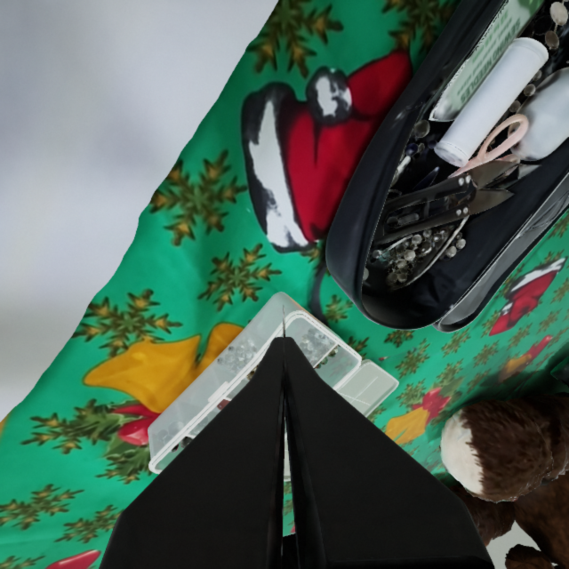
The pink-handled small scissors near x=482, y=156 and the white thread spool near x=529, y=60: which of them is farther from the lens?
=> the pink-handled small scissors
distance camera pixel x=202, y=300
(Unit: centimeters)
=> 18 cm
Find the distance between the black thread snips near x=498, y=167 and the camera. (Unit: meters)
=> 0.19 m
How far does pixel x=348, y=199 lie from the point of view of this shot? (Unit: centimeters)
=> 18 cm
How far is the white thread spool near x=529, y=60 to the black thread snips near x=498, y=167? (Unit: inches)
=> 2 in
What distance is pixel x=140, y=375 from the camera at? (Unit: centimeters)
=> 19 cm
